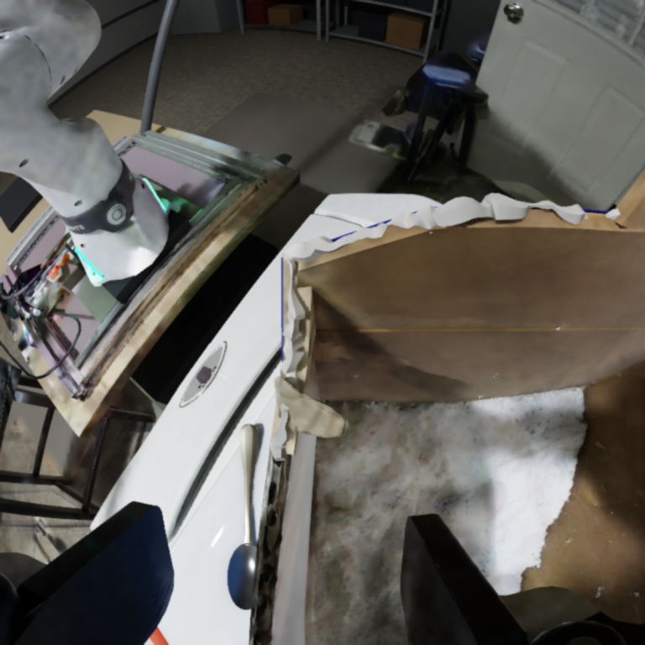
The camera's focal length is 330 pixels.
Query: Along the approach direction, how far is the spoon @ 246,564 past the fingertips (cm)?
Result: 19.7 centimeters
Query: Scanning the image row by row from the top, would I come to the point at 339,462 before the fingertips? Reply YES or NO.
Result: YES
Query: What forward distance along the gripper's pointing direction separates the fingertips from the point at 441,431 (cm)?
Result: 11.5 centimeters
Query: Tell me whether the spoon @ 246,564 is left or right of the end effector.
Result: left
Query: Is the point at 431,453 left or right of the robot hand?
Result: right
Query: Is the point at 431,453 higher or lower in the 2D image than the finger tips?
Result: higher
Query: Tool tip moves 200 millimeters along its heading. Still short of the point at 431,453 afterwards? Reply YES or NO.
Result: NO
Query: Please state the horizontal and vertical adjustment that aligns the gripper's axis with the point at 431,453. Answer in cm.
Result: right by 7.1 centimeters / down by 1.6 centimeters
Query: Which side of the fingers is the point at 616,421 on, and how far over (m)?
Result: right by 0.154 meters
